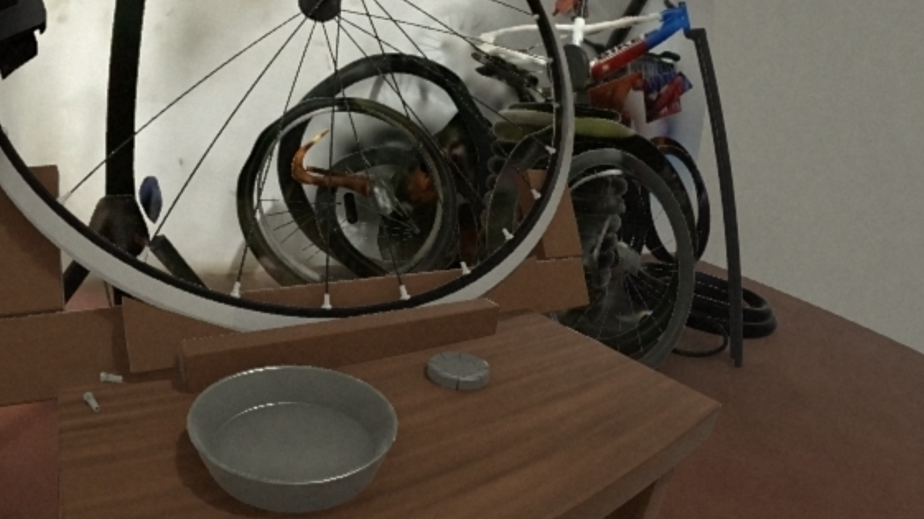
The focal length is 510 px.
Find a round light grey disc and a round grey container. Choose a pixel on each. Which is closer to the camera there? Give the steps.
Round light grey disc: at (443, 368), depth ≈ 33.0 cm
Round grey container: at (336, 429), depth ≈ 25.3 cm
Comparison: 25.3 < 33.0
Answer: round grey container
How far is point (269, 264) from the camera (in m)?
1.322
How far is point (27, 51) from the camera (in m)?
0.195
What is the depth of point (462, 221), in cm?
169.8
